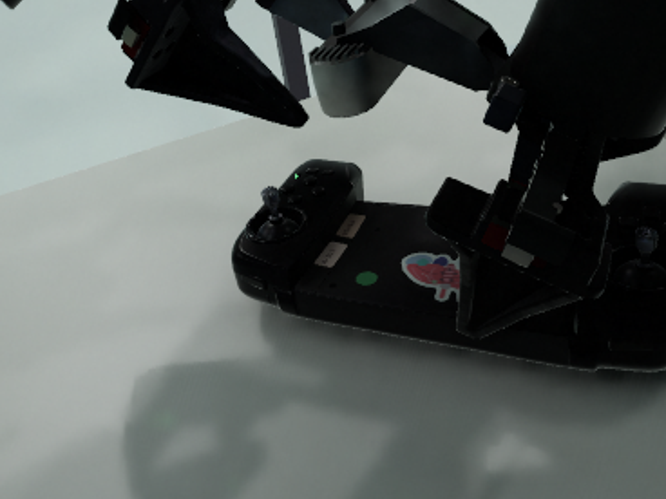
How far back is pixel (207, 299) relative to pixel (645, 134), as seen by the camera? ~140 mm.
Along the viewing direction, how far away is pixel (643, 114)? ~240 mm.
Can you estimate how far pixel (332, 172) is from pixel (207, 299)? ~97 mm.
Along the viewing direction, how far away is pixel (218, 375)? ~336 mm.
